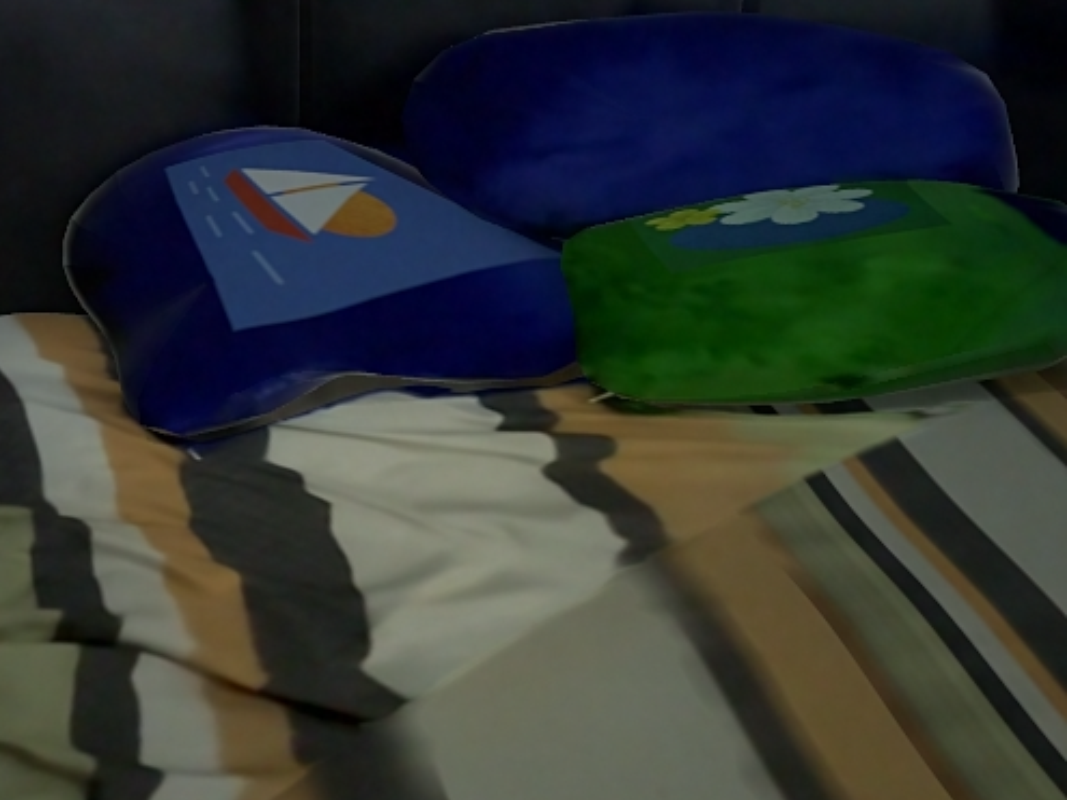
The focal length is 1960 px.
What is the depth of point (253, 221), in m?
1.226
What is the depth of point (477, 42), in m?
1.310
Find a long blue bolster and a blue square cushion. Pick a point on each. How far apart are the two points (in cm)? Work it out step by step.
Long blue bolster: pixel (783, 117), depth ~ 126.0 cm
Blue square cushion: pixel (229, 307), depth ~ 117.5 cm
Offset across the image ~ 37.1 cm
Depth offset = 126.0 - 117.5 = 8.5 cm
Total distance = sqrt(offset across the image**2 + depth offset**2) = sqrt(37.1**2 + 8.5**2) = 38.1 cm
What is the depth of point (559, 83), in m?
1.277
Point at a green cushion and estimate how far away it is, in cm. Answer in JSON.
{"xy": [986, 309], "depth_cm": 118.3}
